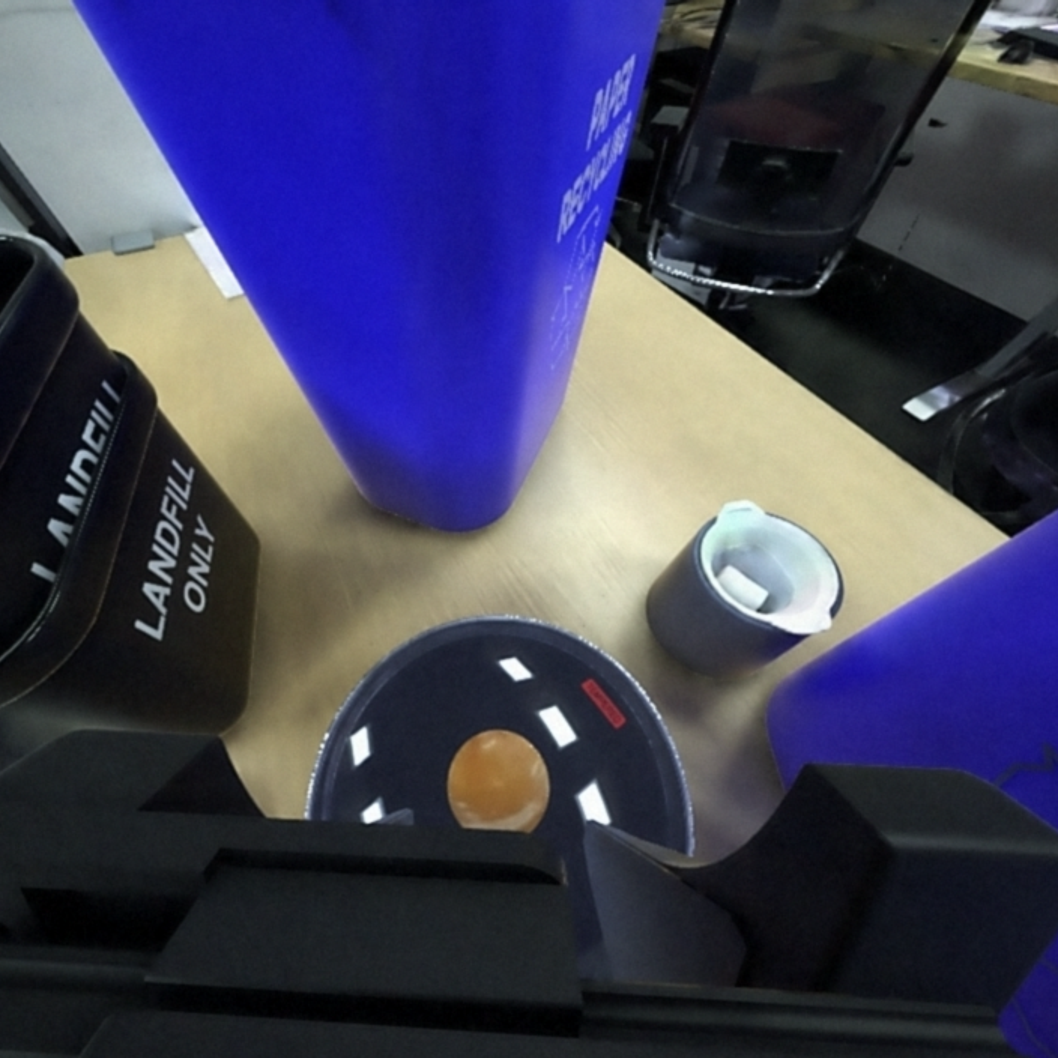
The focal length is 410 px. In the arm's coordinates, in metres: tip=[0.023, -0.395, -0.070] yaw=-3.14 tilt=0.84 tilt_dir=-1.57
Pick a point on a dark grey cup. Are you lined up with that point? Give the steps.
Dark grey cup: at (677, 610)
Where the gripper would land if lowered straight down: (498, 821)
Offset right in the image ≈ 0.113 m
Offset up in the image ≈ 0.124 m
Image right, in the arm's axes = (cos(yaw), sin(yaw)) = (cos(-3.14), sin(-3.14)) = (-1.000, -0.002)
Image up, in the arm's axes = (-sin(yaw), cos(yaw)) = (0.002, -1.000)
Move = offset right · image right + offset up · image up = 0.113 · (-1.000, -0.002) + 0.124 · (0.002, -1.000) = (-0.113, -0.124) m
Goal = tip + move = (0.023, -0.395) + (-0.113, -0.124) = (-0.090, -0.519) m
Length of the move = √((-0.113)² + (-0.124)²) = 0.168 m
Lined up (within 0.02 m)? 0.168 ≥ 0.02, so no
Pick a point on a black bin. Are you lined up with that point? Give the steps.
Black bin: at (142, 660)
Where the gripper would land if lowered straight down: (498, 821)
Offset right in the image ≈ -0.162 m
Offset up in the image ≈ 0.055 m
Image right, in the arm's axes = (cos(yaw), sin(yaw)) = (cos(-3.14), sin(-3.14)) = (-1.000, -0.002)
Image up, in the arm's axes = (-sin(yaw), cos(yaw)) = (0.002, -1.000)
Move = offset right · image right + offset up · image up = -0.162 · (-1.000, -0.002) + 0.055 · (0.002, -1.000) = (0.162, -0.055) m
Goal = tip + move = (0.023, -0.395) + (0.162, -0.055) = (0.185, -0.450) m
Length of the move = √(0.162² + (-0.055)²) = 0.171 m
Lined up (within 0.02 m)? 0.171 ≥ 0.02, so no
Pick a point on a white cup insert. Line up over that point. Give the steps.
White cup insert: at (783, 553)
Where the gripper would land if lowered straight down: (498, 821)
Offset right in the image ≈ 0.177 m
Offset up in the image ≈ 0.156 m
Image right, in the arm's axes = (cos(yaw), sin(yaw)) = (cos(-3.14), sin(-3.14)) = (-1.000, -0.002)
Image up, in the arm's axes = (-sin(yaw), cos(yaw)) = (0.002, -1.000)
Move = offset right · image right + offset up · image up = 0.177 · (-1.000, -0.002) + 0.156 · (0.002, -1.000) = (-0.177, -0.156) m
Goal = tip + move = (0.023, -0.395) + (-0.177, -0.156) = (-0.154, -0.551) m
Length of the move = √((-0.177)² + (-0.156)²) = 0.236 m
Lined up already (within 0.02 m)? 0.236 ≥ 0.02, so no
